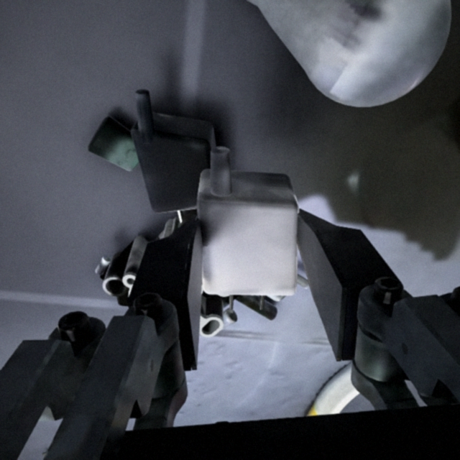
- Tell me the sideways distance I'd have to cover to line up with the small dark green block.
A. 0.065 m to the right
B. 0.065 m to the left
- B
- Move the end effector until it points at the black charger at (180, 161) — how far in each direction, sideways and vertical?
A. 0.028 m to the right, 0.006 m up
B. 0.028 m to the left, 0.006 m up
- B
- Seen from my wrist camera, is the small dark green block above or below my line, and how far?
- 0.011 m up.
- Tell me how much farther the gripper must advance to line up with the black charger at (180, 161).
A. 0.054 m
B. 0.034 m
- A
